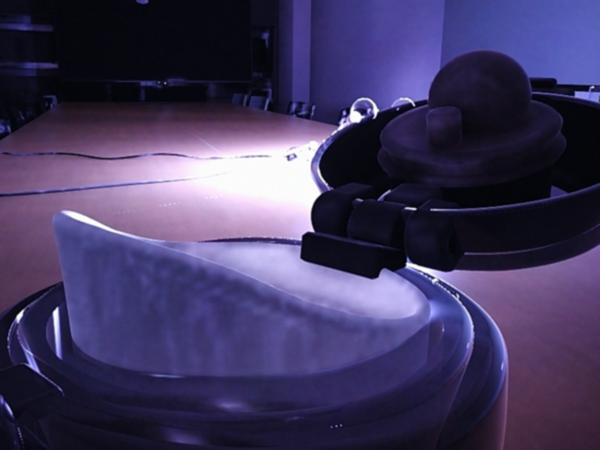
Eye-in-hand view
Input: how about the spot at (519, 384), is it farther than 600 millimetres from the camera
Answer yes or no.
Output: No.
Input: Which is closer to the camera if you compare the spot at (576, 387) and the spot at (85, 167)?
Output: The spot at (576, 387).
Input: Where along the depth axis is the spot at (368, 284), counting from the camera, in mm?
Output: Around 83 millimetres.
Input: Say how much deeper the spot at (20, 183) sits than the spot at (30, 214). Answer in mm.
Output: Around 274 millimetres.
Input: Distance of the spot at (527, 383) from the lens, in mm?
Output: Around 453 millimetres.
